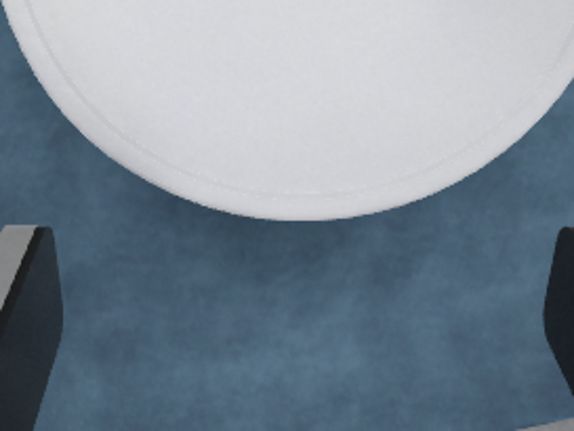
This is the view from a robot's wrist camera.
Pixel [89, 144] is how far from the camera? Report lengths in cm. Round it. Approximately 21 cm.
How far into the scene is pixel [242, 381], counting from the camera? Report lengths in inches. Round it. 8 in, roughly.
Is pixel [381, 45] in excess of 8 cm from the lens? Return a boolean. True
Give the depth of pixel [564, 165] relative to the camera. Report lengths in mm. 211 mm, roughly.
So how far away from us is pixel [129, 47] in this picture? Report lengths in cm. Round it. Approximately 13 cm.
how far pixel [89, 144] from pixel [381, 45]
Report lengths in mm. Around 97 mm, point to point.
